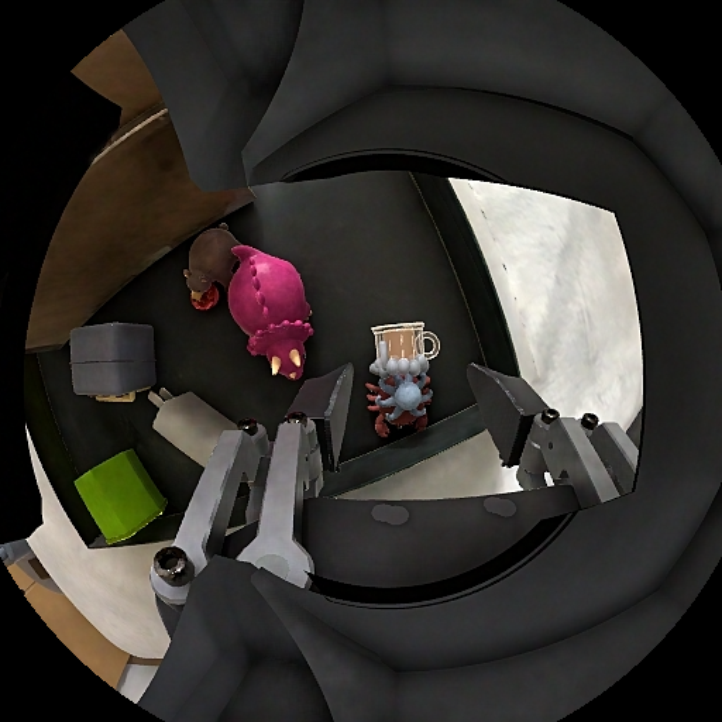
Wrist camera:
Q: What depth does the camera see the point at [169, 358] at? Give it in cm.
A: 14.5
Q: Depth to the green hexagonal container near [123, 481], please. Give it in cm.
A: 11.4
Q: Depth of the white plug charger near [202, 437] from the viewer? Give it in cm.
A: 11.7
Q: Camera distance of the point at [106, 261]? Give it in cm.
A: 10.0
Q: How far apart, point to point, are the green hexagonal container near [123, 481] and the white plug charger near [202, 437]? Give it in cm.
A: 7.2
